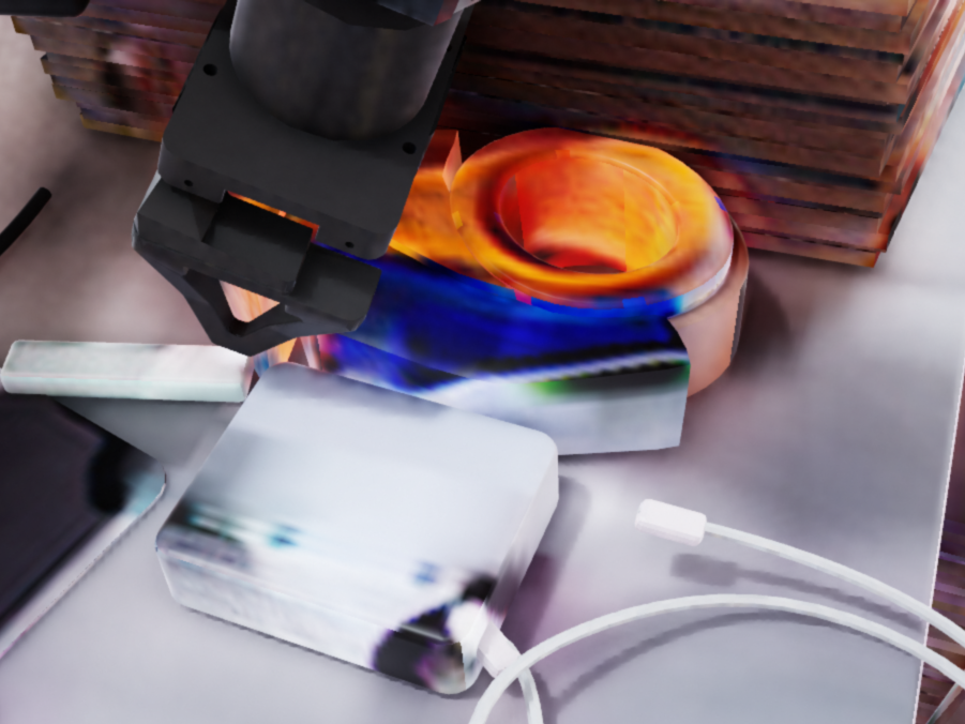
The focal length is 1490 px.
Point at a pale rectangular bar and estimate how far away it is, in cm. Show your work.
Pixel: (86, 365)
Edges: (3, 366), (252, 374)
Size in the image = √((252 − 3)² + (374 − 366)²) = 249 px
Physical size ≈ 8.4 cm
Depth = focal length × physical size ÷ size in the image = 1490 × 8.4 ÷ 249 = 50.3 cm
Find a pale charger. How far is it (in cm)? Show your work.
Pixel: (357, 508)
Edges: (202, 464), (524, 573)
Size in the image = √((524 − 202)² + (573 − 464)²) = 340 px
Physical size ≈ 10.0 cm
Depth = focal length × physical size ÷ size in the image = 1490 × 10.0 ÷ 340 = 43.8 cm
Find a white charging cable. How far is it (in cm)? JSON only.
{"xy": [497, 652], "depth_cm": 40.5}
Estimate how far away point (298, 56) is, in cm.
37.5
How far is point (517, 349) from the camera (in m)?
0.440
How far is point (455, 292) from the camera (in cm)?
45.5
